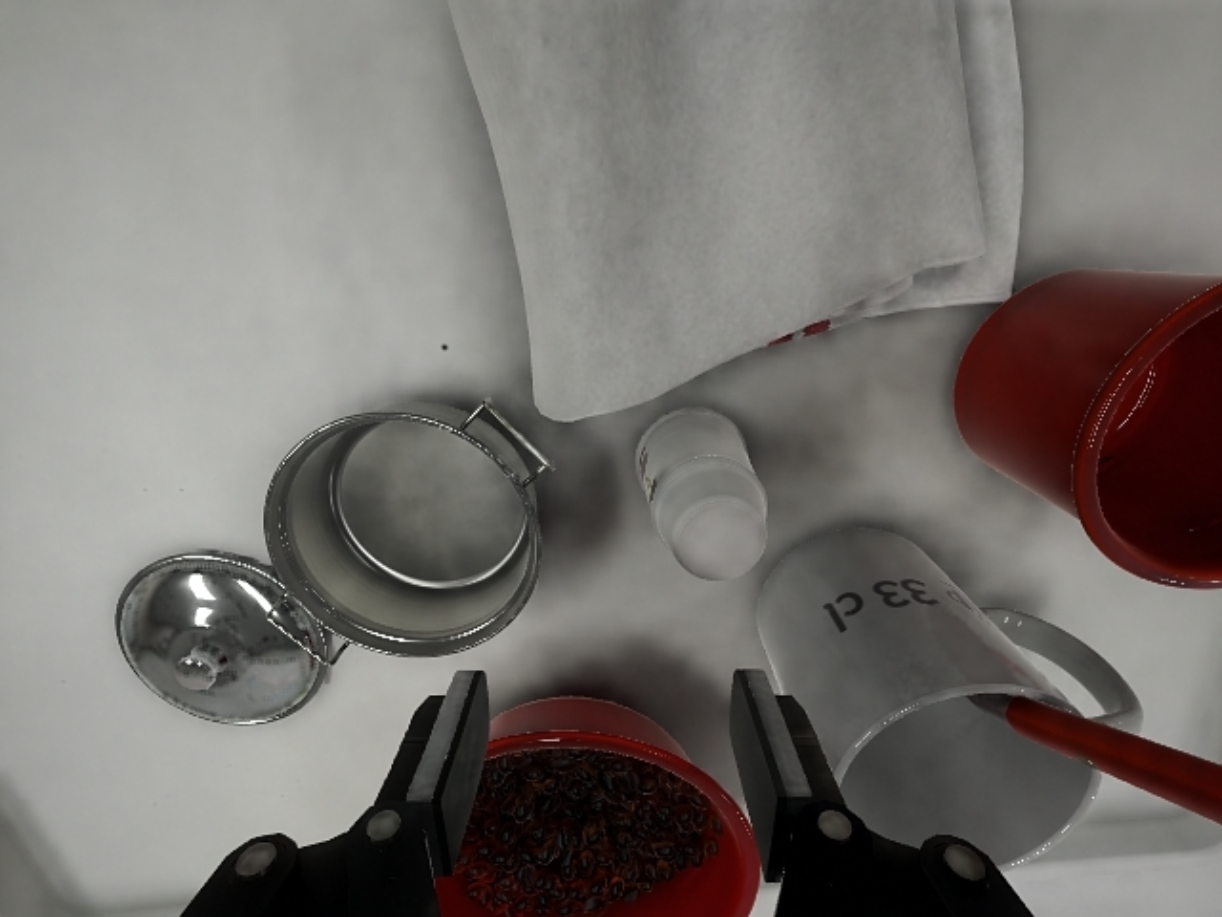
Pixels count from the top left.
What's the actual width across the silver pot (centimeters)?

Around 9.9 cm, I'd say.

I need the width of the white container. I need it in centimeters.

Maybe 3.6 cm.

